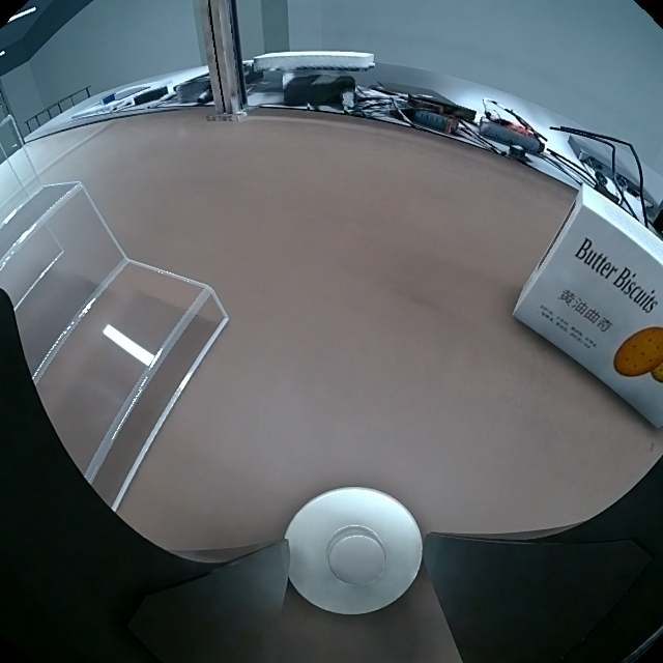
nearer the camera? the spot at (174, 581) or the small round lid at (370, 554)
spot at (174, 581)
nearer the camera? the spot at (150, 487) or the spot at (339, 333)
spot at (150, 487)
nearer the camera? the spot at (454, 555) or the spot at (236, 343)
spot at (454, 555)
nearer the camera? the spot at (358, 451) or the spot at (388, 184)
spot at (358, 451)
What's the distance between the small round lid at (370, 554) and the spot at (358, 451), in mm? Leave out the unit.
54
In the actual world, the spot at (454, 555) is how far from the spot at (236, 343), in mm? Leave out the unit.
149
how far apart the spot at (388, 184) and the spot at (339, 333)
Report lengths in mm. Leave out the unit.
176
